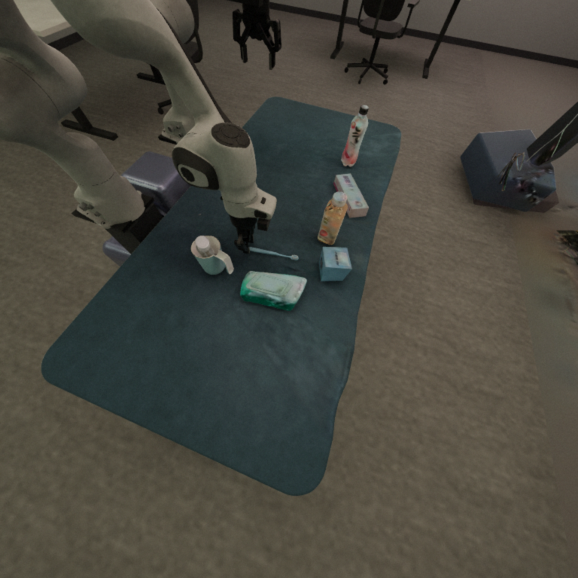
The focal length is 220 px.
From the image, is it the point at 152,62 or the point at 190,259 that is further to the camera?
the point at 190,259

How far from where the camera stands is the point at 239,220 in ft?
1.832

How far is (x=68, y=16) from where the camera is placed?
0.951 ft

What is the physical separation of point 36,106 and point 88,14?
0.320m

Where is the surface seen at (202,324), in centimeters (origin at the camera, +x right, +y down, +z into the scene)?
(-24.2, 10.0, 60.7)

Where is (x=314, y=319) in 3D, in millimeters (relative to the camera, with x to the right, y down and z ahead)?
(74, 89, 631)

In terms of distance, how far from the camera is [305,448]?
0.492m

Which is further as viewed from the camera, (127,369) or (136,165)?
(136,165)

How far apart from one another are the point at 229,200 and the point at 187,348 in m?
0.393

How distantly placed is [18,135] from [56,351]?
496 millimetres

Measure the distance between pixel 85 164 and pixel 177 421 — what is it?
27.75 inches

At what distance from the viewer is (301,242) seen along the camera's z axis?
2.475 ft

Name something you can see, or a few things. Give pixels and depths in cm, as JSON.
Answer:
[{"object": "small blue box", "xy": [331, 261], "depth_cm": 62.5}, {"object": "drink bottle", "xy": [360, 128], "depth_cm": 80.9}]

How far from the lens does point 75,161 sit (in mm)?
562

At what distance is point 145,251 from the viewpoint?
705mm

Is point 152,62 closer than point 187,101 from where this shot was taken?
Yes

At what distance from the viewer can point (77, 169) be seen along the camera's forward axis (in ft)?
1.902

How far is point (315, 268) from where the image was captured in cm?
71.0
